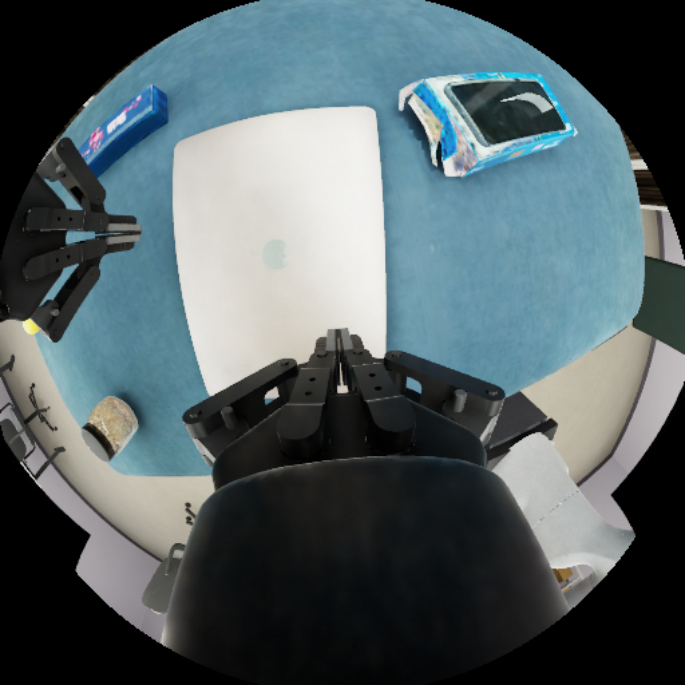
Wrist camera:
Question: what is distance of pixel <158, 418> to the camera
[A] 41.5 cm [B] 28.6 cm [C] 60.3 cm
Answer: B

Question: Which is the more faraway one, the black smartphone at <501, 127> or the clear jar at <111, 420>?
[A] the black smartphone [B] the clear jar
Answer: B

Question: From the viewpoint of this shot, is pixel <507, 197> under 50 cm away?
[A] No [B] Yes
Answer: B

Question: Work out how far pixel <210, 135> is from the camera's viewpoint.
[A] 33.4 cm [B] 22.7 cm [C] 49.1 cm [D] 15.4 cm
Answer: D

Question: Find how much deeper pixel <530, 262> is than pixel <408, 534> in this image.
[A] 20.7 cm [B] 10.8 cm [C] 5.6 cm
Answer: A

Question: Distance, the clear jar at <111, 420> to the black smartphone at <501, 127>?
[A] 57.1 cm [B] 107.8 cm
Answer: A

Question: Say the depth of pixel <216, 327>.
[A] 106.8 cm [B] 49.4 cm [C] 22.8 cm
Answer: C

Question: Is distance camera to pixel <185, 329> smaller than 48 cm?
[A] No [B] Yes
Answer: B

